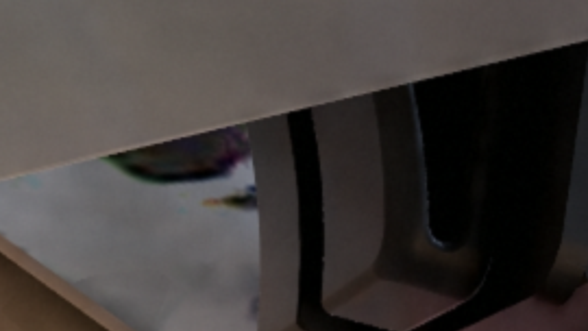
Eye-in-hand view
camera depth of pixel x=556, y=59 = 11 centimetres.
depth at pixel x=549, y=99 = 11 centimetres.
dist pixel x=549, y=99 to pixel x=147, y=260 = 9 centimetres.
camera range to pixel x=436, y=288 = 11 centimetres.
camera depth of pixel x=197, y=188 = 20 centimetres.
